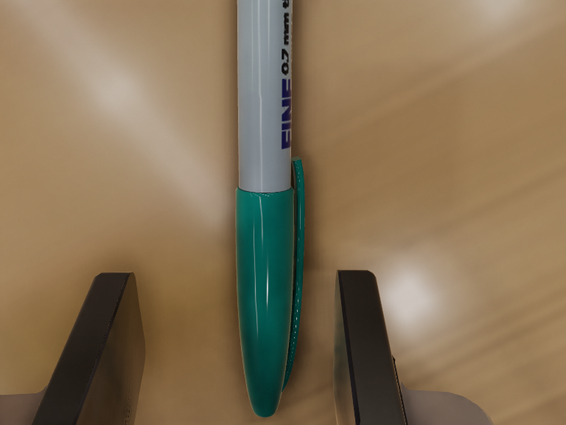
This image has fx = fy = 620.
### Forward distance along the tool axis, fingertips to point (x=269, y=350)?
Roughly 0.6 cm

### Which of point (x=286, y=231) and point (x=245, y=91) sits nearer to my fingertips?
Point (x=286, y=231)

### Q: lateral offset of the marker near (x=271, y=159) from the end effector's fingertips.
Right: 0.6 cm

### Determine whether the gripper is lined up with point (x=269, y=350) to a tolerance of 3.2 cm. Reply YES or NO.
YES

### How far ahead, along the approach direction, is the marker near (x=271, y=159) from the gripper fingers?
Roughly 1.6 cm

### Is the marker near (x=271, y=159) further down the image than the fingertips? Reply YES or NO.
NO

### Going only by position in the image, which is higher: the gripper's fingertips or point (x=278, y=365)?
The gripper's fingertips

